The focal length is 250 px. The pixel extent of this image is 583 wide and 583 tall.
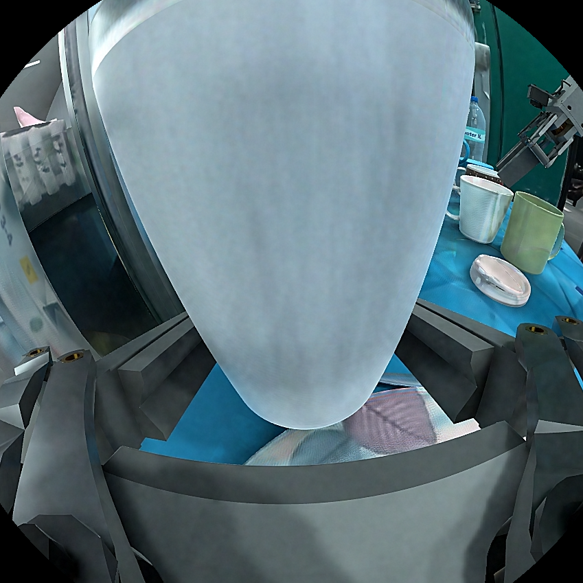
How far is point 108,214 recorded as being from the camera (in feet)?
0.71

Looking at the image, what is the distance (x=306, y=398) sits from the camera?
64 millimetres

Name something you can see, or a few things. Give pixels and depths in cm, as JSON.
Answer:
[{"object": "white tumbler", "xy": [253, 76], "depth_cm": 1.7}, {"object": "green mug", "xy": [526, 245], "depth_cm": 21.4}, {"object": "white mug", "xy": [483, 203], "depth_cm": 25.1}]

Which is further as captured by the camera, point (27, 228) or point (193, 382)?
point (27, 228)

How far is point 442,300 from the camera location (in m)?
0.21

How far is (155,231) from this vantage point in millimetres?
37

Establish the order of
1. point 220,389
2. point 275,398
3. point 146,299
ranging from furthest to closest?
point 146,299 > point 220,389 > point 275,398

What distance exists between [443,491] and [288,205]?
1.37 inches

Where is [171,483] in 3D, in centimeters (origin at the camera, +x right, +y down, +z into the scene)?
(-1.3, 2.0, 1.8)

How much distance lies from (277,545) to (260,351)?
0.04m

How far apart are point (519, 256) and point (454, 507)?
37.1cm

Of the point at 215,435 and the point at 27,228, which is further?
the point at 27,228

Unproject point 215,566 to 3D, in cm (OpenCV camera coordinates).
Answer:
(-0.6, 2.1, 0.9)

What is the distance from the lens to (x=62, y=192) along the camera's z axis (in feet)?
0.66

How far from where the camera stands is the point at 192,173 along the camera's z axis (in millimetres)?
26

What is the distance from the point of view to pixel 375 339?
52 millimetres

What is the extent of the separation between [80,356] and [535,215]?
0.39m

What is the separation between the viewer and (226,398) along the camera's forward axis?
16.0 centimetres
